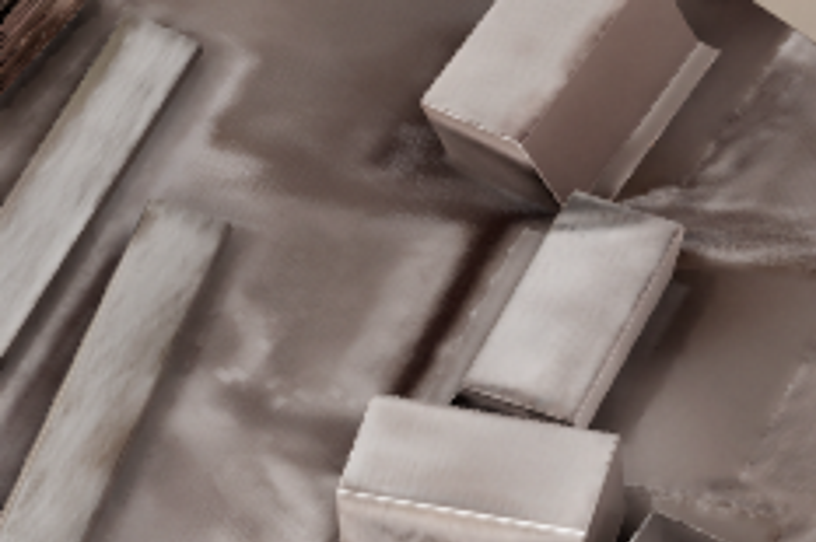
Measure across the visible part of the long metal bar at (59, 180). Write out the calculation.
True size ≈ 3.7 cm
Edges: (28, 161), (104, 209)
Size in the image = √((104 - 28)² + (209 - 161)²) = 90 px
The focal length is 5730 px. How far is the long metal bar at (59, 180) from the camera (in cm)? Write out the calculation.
Depth = focal length · true size / size in the image = 5730 · 3.7 / 90 = 235.6 cm
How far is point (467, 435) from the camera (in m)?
2.155
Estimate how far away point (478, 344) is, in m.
2.224
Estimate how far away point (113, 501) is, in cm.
220.2
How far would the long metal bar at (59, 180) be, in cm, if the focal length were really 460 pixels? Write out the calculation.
Depth = focal length · true size / size in the image = 460 · 3.7 / 90 = 18.9 cm
